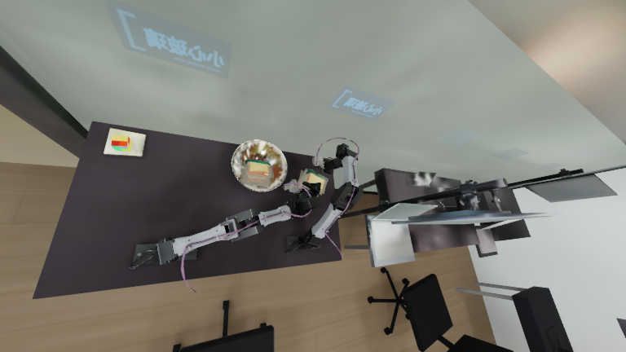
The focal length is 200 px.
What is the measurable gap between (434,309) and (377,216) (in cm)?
132.8

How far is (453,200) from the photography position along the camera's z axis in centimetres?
188.5

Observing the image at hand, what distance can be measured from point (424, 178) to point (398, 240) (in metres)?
0.80

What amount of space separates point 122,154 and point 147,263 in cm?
47.9

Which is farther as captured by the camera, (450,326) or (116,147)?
(450,326)

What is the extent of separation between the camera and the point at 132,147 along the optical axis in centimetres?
87.0

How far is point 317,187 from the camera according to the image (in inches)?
40.99

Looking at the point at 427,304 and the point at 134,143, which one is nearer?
the point at 134,143

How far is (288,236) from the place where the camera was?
1044 mm

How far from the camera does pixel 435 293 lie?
181.4cm

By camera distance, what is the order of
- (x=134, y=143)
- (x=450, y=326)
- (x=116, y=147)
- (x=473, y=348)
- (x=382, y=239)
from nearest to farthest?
(x=116, y=147), (x=134, y=143), (x=382, y=239), (x=473, y=348), (x=450, y=326)

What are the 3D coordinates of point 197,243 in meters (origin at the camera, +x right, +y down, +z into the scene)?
(-0.409, 0.238, 0.693)

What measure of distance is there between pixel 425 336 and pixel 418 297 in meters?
0.28

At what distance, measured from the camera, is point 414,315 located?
1630mm

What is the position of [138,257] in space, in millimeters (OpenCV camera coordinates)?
(-666, 314, 748)

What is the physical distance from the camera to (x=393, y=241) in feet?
4.01

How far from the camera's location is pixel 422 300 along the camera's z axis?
1.72 meters

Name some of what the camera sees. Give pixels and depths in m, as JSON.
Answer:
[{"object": "wrapped bread pack", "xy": [266, 169], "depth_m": 1.055}, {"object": "office chair", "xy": [434, 321], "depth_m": 1.709}]
